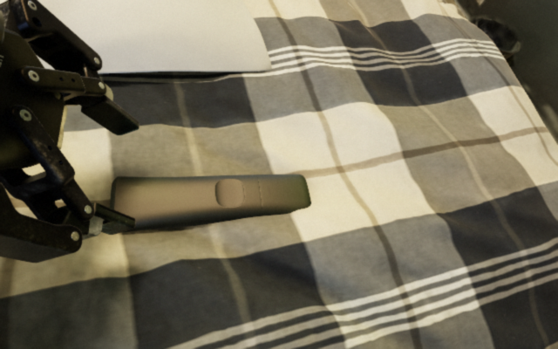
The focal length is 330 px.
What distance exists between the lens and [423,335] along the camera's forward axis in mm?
299

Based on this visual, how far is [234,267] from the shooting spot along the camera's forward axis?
0.921 feet

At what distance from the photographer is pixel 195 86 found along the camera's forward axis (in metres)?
0.375

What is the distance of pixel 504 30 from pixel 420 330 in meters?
1.767

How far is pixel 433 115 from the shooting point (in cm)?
42.3

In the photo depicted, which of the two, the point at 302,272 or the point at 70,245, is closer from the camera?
the point at 70,245

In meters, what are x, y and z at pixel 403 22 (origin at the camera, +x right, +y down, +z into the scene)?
(0.196, -0.241, 0.517)

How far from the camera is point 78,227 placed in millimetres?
182

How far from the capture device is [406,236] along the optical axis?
12.67 inches

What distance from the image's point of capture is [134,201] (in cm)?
28.4

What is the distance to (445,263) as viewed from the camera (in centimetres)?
32.1

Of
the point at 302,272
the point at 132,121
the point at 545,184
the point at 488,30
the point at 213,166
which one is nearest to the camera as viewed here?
the point at 132,121

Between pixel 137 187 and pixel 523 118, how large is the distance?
495mm

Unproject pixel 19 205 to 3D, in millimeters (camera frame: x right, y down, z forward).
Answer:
(-202, 24, 255)

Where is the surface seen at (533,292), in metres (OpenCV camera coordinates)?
(0.266, 0.124, 0.342)

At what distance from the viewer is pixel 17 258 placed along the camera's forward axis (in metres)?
0.164

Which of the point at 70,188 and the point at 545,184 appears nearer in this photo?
the point at 70,188

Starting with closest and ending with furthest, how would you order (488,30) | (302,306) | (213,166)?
(302,306) < (213,166) < (488,30)

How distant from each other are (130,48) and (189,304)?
25.5 cm

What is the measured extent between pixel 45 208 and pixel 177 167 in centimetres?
14.7

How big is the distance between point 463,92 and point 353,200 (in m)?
0.254

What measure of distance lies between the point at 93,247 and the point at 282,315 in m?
0.160

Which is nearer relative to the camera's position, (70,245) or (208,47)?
(70,245)
